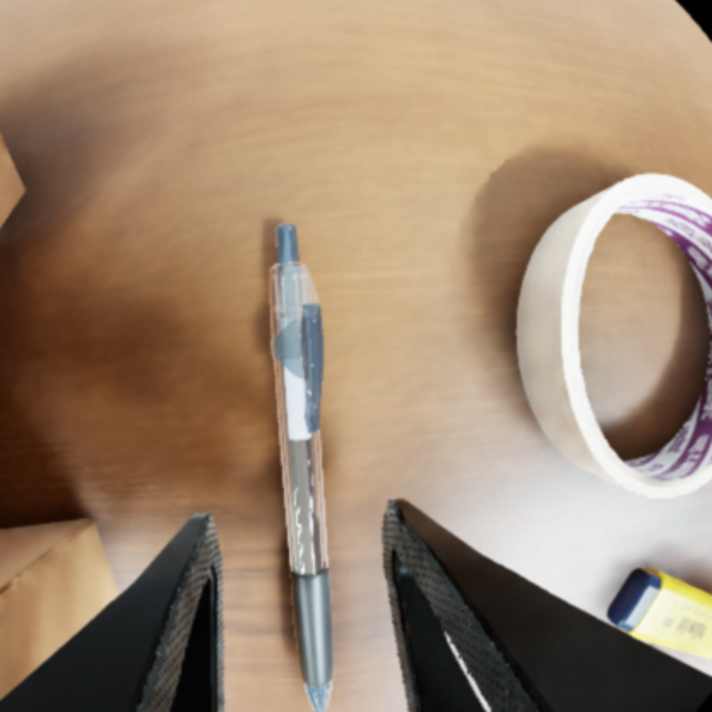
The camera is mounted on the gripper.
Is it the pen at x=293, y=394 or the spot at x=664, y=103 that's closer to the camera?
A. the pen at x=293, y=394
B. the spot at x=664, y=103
A.
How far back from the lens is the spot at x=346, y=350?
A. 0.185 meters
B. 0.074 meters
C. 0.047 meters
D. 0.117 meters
D.
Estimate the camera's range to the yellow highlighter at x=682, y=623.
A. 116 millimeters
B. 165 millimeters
A.
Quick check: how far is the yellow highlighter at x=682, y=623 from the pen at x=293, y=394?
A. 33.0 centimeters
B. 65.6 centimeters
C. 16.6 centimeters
C.
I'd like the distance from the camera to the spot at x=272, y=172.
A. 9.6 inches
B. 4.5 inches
B.
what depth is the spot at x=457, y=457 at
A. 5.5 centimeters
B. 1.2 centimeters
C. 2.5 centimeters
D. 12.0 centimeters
D.
